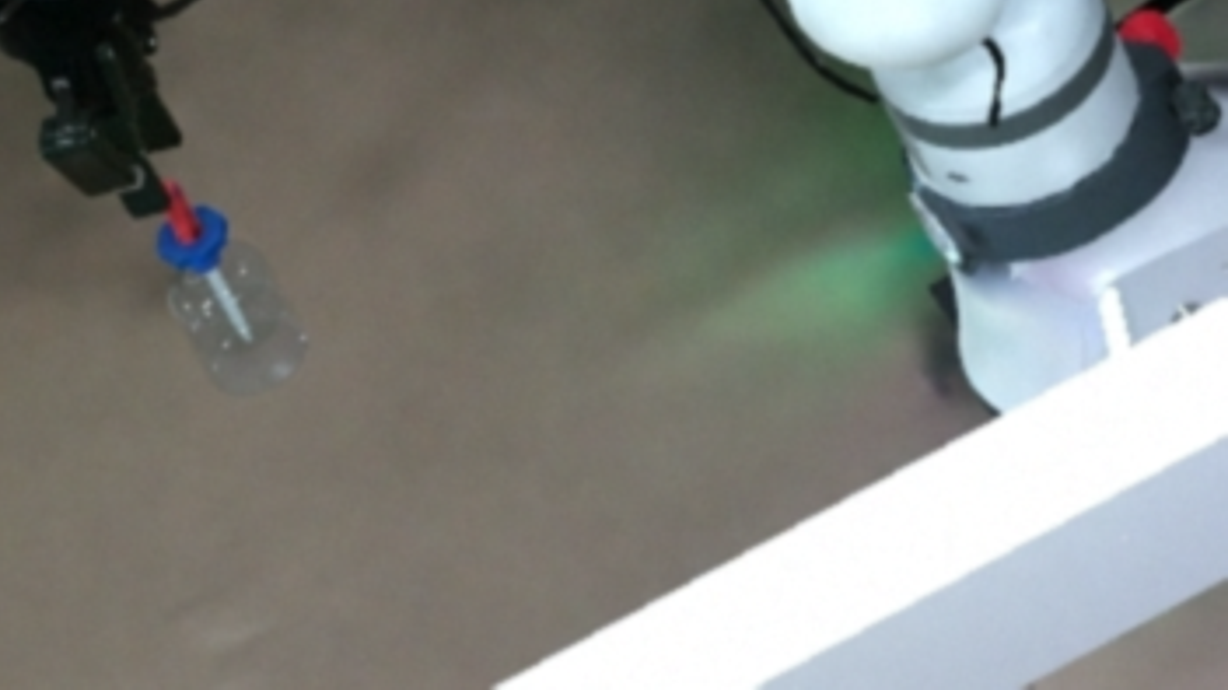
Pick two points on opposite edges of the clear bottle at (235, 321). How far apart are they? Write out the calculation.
Physical span ≈ 5.5 cm
Edges: (189, 346), (286, 295)
Apparent span = √((286 − 189)² + (346 − 295)²) = 110 px
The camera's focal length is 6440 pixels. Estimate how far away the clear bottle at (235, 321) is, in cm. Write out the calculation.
Depth = focal length × physical span ÷ apparent span = 6440 × 5.5 ÷ 110 = 322.0 cm
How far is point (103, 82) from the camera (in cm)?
310.0
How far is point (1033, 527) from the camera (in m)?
1.351
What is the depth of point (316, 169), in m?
3.349
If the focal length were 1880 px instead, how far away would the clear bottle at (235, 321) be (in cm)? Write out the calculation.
Depth = focal length × physical span ÷ apparent span = 1880 × 5.5 ÷ 110 = 94.0 cm
